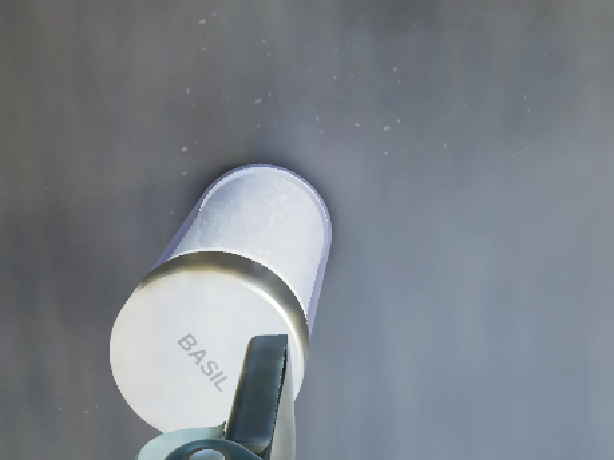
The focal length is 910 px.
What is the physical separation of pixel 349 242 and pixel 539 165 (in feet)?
0.22

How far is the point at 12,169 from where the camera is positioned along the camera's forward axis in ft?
0.98

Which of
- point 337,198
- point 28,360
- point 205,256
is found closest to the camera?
point 205,256

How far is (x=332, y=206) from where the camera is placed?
0.956 feet

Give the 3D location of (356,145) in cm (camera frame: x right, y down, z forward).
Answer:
(1.6, -2.7, 28.4)

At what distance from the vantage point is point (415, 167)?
0.932 ft

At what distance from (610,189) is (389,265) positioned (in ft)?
0.24

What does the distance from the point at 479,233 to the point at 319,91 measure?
0.07 metres

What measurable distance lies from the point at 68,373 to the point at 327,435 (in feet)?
0.30

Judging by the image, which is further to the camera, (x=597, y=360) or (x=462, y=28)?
(x=597, y=360)

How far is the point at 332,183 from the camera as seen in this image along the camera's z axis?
28.9 cm

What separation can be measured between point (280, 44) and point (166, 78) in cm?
3.7

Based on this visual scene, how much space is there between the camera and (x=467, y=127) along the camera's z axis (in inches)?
10.93

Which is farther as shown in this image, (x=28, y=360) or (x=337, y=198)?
(x=28, y=360)

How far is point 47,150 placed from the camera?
0.29 metres

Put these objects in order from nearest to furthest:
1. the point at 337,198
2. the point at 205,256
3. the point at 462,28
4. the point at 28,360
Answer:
the point at 205,256, the point at 462,28, the point at 337,198, the point at 28,360

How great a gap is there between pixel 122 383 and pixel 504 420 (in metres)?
0.15

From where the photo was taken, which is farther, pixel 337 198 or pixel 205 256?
pixel 337 198

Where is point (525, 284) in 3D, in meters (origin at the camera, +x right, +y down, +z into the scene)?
(0.072, 0.018, 0.294)

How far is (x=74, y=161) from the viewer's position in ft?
0.97

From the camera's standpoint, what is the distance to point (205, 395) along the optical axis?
8.40 inches

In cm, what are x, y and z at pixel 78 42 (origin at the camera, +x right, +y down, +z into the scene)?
(-6.9, -5.7, 28.2)

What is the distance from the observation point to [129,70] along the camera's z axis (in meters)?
0.28
